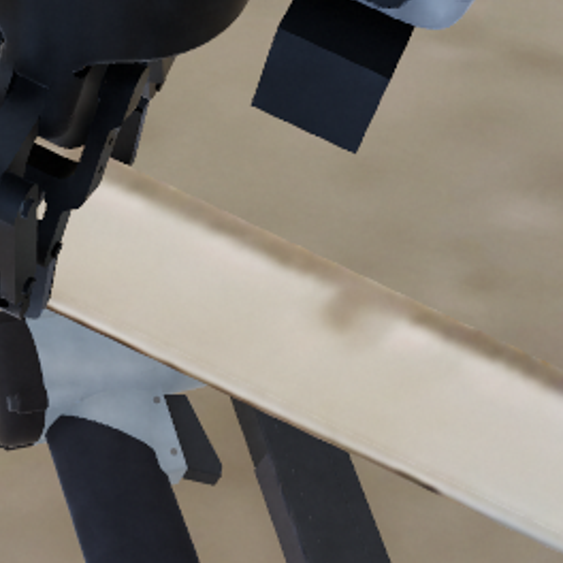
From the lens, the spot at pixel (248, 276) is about 426 mm away.
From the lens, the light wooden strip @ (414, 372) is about 421 mm away.
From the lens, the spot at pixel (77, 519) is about 482 mm away.
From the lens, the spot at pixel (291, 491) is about 506 mm away.
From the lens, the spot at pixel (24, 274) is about 349 mm away.
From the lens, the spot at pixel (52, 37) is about 303 mm away.
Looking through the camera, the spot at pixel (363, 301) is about 431 mm away.
